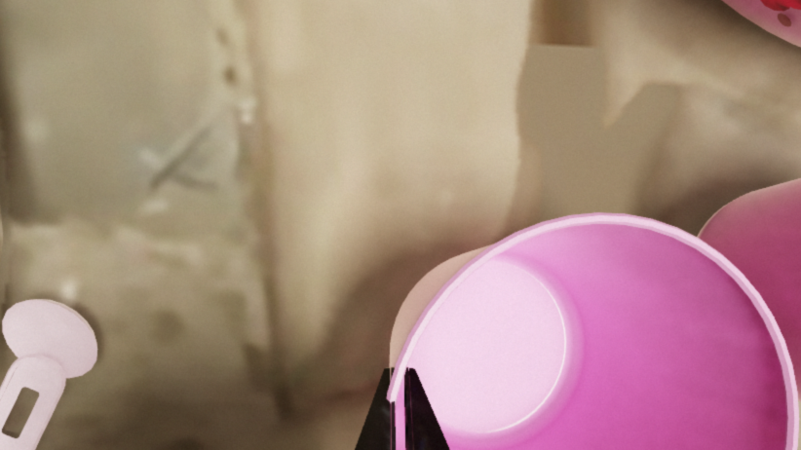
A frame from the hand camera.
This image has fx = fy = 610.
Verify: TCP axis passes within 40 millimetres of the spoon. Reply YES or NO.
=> NO
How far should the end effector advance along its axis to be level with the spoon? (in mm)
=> The approach depth from the fingertips to the spoon is about 39 millimetres.
